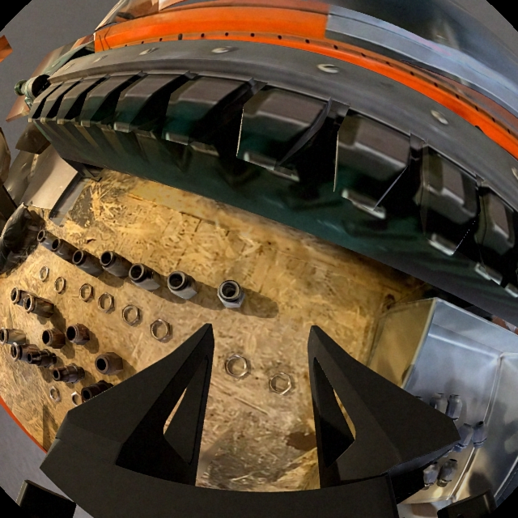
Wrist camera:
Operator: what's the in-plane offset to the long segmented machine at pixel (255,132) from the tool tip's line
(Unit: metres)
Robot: left 0.003 / up 0.087
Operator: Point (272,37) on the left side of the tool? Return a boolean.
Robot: False
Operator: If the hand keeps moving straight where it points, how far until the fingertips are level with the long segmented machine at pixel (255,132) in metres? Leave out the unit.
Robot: 0.029
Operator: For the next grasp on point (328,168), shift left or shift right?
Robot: right
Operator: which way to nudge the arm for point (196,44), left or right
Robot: left
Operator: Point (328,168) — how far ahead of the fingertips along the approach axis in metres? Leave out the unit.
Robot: 0.036
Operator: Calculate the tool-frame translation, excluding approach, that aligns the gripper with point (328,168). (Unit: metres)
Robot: right 0.032 / up 0.071
